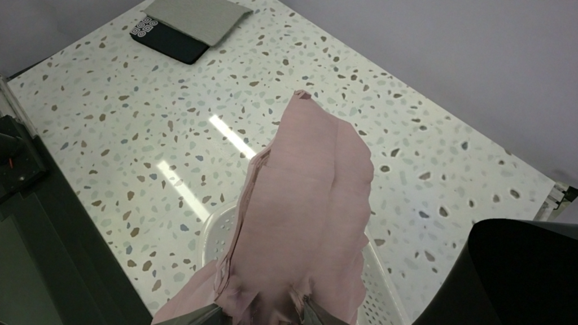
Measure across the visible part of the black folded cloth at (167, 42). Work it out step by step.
True span ≈ 7.8 cm
Edges: (162, 54), (174, 29)
Span in pixels = √((174 − 162)² + (54 − 29)²) = 28 px
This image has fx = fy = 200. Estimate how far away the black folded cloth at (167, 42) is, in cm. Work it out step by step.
Distance = focal length × true span ÷ span in pixels = 200 × 7.8 ÷ 28 = 55.7 cm
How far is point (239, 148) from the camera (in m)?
0.44
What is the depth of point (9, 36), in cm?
51.1
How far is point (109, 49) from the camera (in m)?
0.56
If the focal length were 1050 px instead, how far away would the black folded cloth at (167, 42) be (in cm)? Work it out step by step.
Distance = focal length × true span ÷ span in pixels = 1050 × 7.8 ÷ 28 = 292.5 cm
